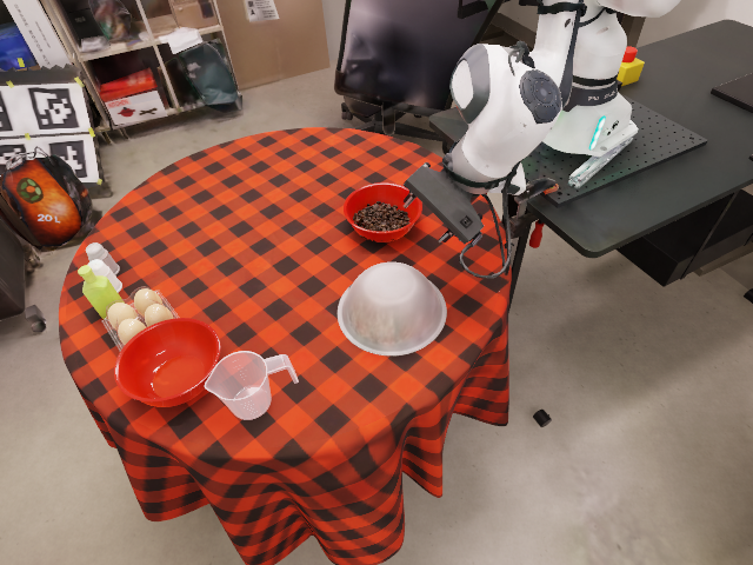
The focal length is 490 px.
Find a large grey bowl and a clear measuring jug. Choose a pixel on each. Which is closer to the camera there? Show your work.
Large grey bowl: pixel (404, 318), depth ≈ 82.1 cm
Clear measuring jug: pixel (251, 399), depth ≈ 71.7 cm
Comparison: 71.7 < 82.1
Closer to the camera: clear measuring jug
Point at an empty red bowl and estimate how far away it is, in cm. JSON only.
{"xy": [178, 351], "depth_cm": 86.0}
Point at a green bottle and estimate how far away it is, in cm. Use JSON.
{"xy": [104, 288], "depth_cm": 86.6}
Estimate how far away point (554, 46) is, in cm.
70.8
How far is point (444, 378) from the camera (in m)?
0.807
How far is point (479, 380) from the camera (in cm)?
100.9
